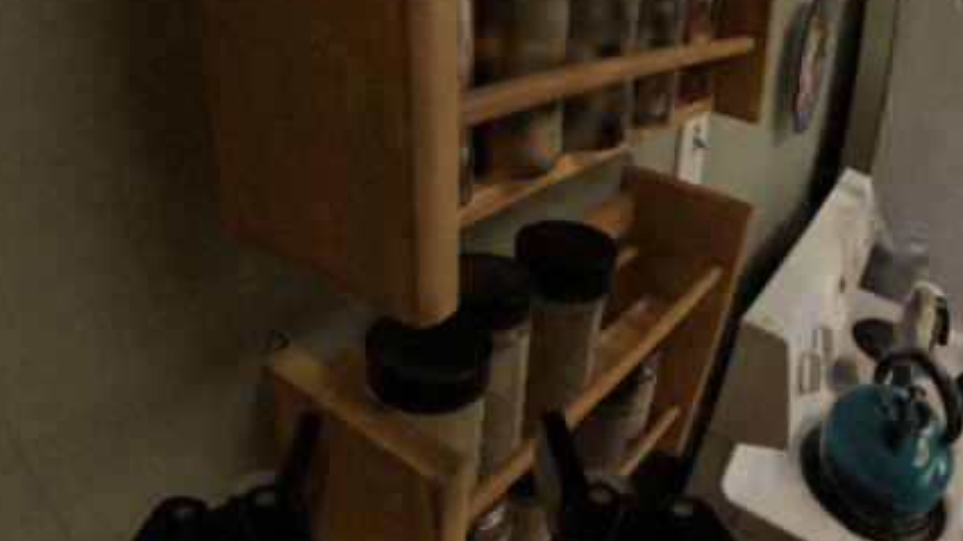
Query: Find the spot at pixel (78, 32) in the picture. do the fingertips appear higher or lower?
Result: Lower
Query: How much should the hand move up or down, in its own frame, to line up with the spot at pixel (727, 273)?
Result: Down 2.7 centimetres
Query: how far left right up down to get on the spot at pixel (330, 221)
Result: Left 2.8 centimetres, up 6.0 centimetres
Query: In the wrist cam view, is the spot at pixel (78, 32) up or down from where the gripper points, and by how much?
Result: Up 12.0 centimetres
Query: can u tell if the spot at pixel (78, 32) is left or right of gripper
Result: Left
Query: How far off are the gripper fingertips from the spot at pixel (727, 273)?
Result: 31.3 centimetres
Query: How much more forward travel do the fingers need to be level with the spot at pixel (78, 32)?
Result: 1.3 centimetres
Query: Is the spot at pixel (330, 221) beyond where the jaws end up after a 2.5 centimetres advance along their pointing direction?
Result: Nope
